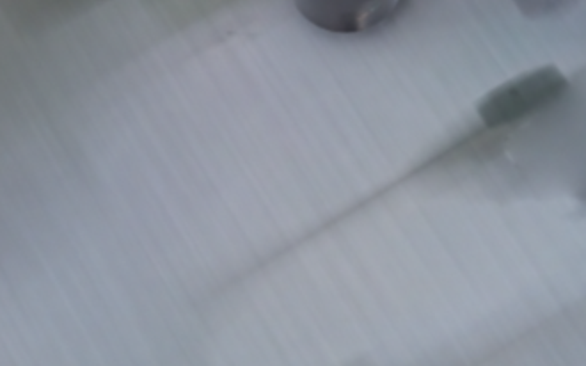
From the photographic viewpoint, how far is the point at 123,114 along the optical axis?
2.923 feet

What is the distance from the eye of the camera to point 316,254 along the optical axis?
856 millimetres

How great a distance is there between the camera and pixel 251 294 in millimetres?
852

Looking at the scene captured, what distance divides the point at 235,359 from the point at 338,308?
2.65 inches

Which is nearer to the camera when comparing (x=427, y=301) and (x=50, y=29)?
(x=427, y=301)

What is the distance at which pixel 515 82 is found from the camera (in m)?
0.88

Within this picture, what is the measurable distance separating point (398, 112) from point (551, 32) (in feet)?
0.36

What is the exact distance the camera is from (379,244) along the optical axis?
85.6 centimetres

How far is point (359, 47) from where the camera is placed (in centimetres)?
89.4

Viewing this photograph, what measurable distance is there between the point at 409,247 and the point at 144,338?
0.542 feet

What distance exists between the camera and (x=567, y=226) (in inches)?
33.52

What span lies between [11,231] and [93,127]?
81 millimetres

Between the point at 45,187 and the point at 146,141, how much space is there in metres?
0.07

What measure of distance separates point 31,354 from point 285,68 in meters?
0.23

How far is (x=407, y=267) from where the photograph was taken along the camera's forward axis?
0.85 metres

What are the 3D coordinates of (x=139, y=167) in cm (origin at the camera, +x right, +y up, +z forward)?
(-9.3, 0.9, 88.0)

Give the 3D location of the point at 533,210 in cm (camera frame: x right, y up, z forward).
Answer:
(14.4, -1.7, 85.6)

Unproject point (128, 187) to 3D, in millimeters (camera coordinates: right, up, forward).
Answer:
(-100, -3, 877)

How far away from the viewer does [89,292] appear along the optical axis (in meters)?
0.86
